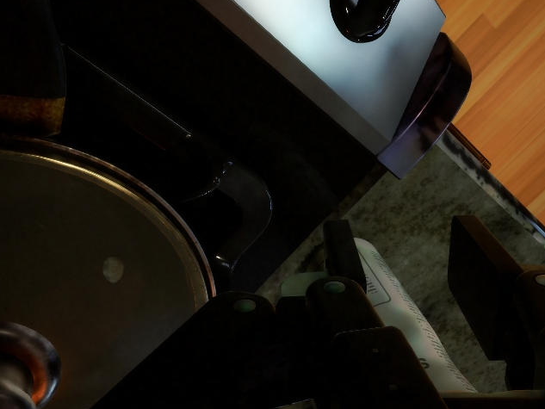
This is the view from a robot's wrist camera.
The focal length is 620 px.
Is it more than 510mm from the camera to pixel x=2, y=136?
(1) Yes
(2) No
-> 2
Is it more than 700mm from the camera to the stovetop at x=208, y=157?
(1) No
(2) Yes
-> 1
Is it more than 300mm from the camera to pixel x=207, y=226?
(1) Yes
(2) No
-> 1
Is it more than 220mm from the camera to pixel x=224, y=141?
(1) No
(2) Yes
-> 2
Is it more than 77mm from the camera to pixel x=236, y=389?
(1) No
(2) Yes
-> 2
